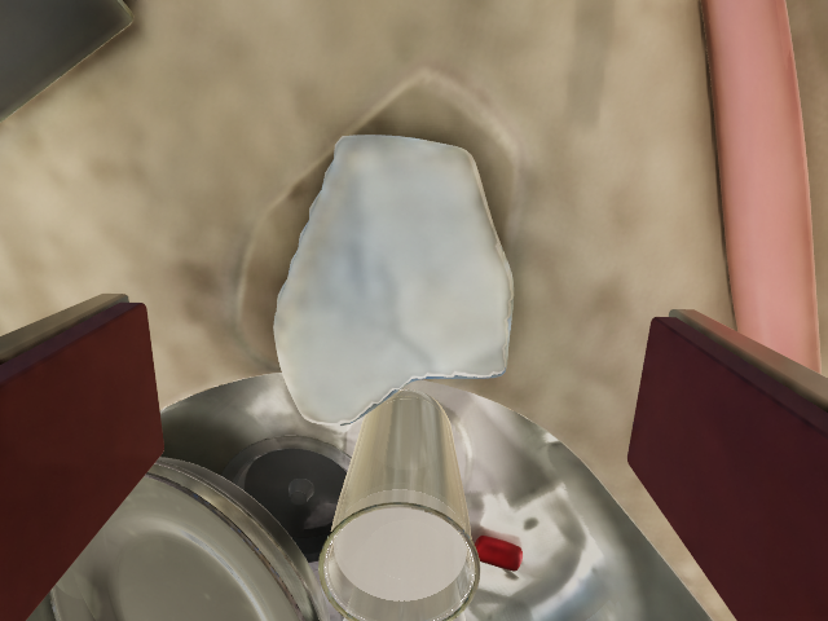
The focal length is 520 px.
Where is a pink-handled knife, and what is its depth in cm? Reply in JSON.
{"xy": [763, 155], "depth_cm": 10.2}
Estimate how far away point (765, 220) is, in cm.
10.6
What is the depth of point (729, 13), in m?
0.10
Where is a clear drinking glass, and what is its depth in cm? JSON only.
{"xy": [415, 528], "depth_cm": 22.7}
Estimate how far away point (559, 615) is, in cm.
36.8
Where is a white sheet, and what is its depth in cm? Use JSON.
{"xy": [412, 273], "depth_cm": 11.4}
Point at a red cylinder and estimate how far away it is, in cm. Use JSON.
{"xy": [493, 556], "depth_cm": 35.3}
